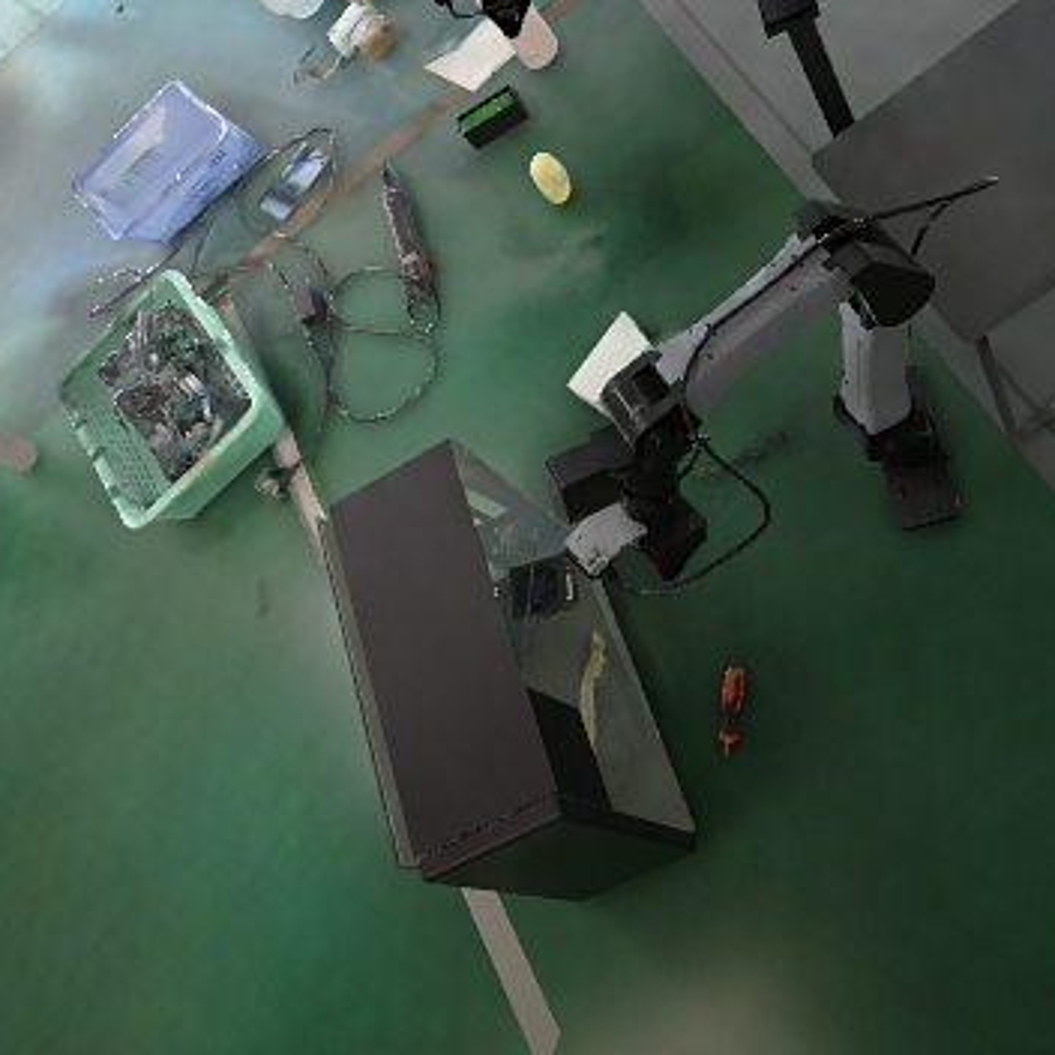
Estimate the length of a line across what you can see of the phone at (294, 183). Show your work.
Physical span ≈ 14.1 cm
Edge pixels: (270, 215), (319, 150)
Span in the image = √((319 - 270)² + (215 - 150)²) = 81 px
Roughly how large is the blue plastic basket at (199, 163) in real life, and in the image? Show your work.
Physical span ≈ 28.9 cm
Edge pixels: (105, 230), (221, 114)
Span in the image = √((221 - 105)² + (230 - 114)²) = 164 px
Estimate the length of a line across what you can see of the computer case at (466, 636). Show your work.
Physical span ≈ 50.8 cm
Edge pixels: (401, 465), (566, 901)
Span in the image = √((566 - 401)² + (901 - 465)²) = 466 px
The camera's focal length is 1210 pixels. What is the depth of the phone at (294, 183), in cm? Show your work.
Distance = focal length × physical span / span in the image = 1210 × 14.1 / 81 = 210.6 cm
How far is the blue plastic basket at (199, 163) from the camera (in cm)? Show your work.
Distance = focal length × physical span / span in the image = 1210 × 28.9 / 164 = 213.2 cm
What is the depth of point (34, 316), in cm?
228.7
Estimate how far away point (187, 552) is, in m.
1.895
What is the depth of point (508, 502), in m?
1.439
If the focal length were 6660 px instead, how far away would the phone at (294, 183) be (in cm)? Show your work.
Distance = focal length × physical span / span in the image = 6660 × 14.1 / 81 = 1159.3 cm
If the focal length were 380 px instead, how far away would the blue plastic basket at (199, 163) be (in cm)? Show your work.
Distance = focal length × physical span / span in the image = 380 × 28.9 / 164 = 67.0 cm
